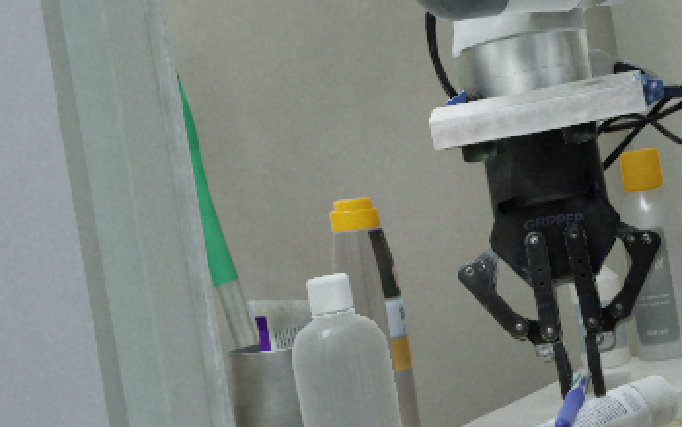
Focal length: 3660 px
Seen from the camera, the point at column 336, row 0 lies at a depth of 10.4 feet.
The point at column 622, row 166 lies at roughly 11.6 feet from the camera.
The distance separating the point at column 628, row 158 and the point at column 530, row 312 is roughly 0.6 feet.
From where the picture was taken, the point at column 530, row 312 is about 11.5 feet away.
The point at column 199, row 22 and the point at column 137, row 254 sit about 5.1 feet from each other.
Of the point at column 199, row 22 and the point at column 628, row 158, the one nearer the lens is the point at column 199, row 22.
The point at column 137, row 254 appears at a camera distance of 4.5 feet.
